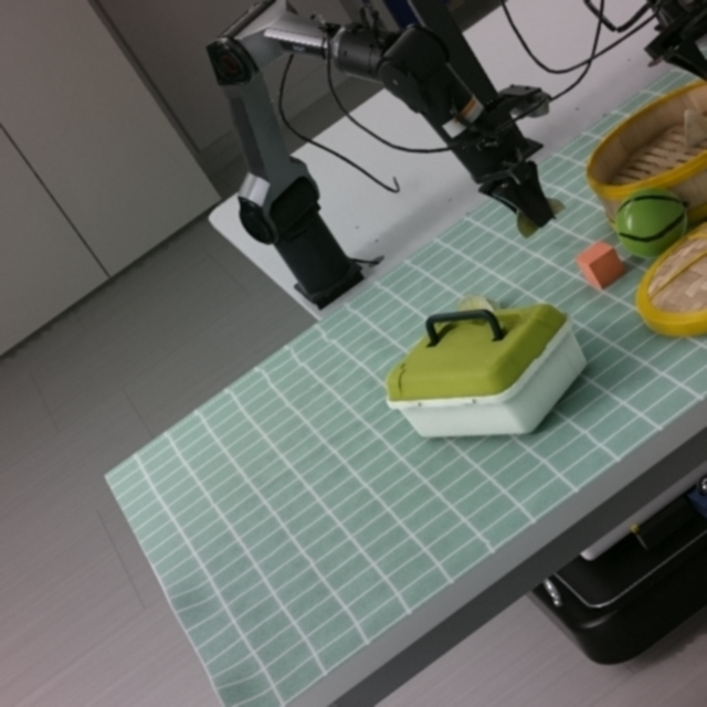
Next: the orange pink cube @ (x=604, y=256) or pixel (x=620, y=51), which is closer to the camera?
the orange pink cube @ (x=604, y=256)
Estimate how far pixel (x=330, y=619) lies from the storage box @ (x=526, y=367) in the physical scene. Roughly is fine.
1 ft
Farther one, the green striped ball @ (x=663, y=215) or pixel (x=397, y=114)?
pixel (x=397, y=114)
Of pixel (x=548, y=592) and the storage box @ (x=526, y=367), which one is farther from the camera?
pixel (x=548, y=592)
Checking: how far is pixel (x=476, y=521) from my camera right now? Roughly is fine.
6 ft
